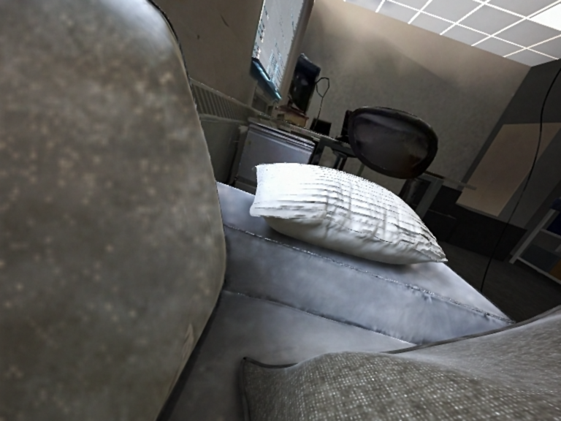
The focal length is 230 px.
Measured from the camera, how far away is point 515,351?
0.673 ft

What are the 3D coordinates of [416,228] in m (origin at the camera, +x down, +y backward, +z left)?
(0.036, -0.449, -0.270)

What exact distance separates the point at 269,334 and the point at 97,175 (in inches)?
12.52

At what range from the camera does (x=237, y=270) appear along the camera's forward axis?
17.49 inches

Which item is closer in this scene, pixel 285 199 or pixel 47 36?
pixel 47 36

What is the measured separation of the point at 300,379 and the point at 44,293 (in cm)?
18.4

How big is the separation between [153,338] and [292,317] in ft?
0.900

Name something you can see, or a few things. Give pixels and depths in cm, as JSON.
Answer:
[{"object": "small white pillow", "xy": [359, 215], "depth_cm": 43.0}]

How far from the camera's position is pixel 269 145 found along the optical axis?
1273mm

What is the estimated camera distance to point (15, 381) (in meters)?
0.101

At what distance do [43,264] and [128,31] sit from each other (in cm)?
20.7

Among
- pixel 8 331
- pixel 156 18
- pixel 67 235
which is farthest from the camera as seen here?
pixel 156 18

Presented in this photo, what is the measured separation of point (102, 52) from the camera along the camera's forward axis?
162 mm

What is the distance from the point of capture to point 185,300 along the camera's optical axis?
242 millimetres

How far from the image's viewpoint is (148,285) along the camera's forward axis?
185 millimetres

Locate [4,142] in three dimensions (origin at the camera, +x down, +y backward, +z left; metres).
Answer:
(-0.030, -0.100, 0.122)

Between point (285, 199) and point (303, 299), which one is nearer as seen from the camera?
point (285, 199)

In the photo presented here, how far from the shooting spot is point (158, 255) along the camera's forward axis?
19.7 cm
